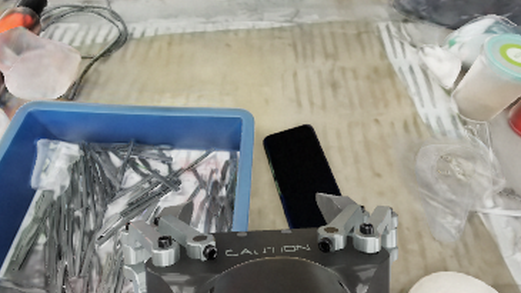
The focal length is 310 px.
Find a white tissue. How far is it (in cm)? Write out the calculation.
Position in the image: (428, 55)
Edges: (421, 45), (456, 77)
Span in the image = √((456 − 421)² + (77 − 45)²) = 47 px
Actual span ≈ 7.6 cm
Depth = focal length × actual span / span in the image = 310 × 7.6 / 47 = 50.1 cm
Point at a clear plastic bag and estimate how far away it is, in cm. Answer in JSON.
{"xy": [436, 196], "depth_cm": 36.4}
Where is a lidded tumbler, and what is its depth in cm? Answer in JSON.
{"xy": [483, 92], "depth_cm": 41.4}
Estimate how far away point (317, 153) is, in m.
0.42
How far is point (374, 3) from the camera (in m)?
0.61
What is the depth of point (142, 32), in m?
0.56
